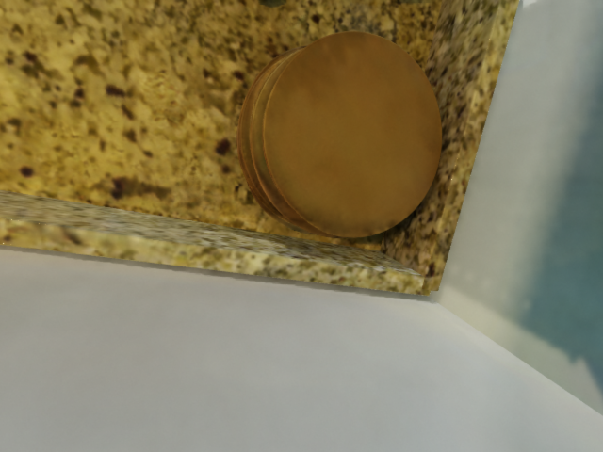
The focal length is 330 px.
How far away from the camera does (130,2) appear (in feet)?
1.003

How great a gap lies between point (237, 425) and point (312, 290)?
16.5cm

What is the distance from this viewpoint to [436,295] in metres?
0.327

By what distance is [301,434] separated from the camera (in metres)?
0.123

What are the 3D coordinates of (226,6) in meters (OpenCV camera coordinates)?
(-0.072, -0.213, 0.322)

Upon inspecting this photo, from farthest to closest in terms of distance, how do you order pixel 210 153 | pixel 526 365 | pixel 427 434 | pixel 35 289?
1. pixel 210 153
2. pixel 526 365
3. pixel 35 289
4. pixel 427 434

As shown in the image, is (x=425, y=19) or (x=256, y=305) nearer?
(x=256, y=305)

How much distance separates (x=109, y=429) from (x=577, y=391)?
0.814 feet

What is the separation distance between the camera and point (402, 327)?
0.244 metres

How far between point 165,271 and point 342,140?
0.182m

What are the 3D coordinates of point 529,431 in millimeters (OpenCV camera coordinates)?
(109, 99, 150)

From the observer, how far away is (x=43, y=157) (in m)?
0.316

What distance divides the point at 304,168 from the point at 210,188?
0.119 meters

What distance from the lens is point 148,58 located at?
1.041 ft

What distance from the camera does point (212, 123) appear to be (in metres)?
0.340

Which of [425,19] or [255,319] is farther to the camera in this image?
[425,19]

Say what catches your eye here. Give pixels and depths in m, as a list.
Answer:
- round brown disc [371, 129]: 0.294 m

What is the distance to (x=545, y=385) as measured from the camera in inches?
7.83
